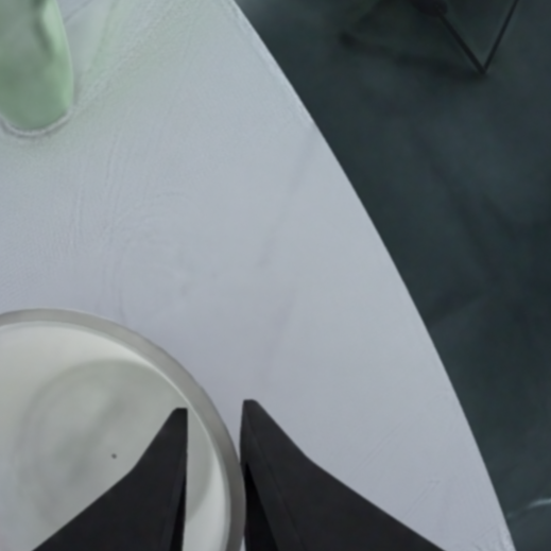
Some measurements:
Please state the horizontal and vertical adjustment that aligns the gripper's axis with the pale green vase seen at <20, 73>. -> left: 82 mm, up: 80 mm
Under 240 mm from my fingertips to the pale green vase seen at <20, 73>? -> yes
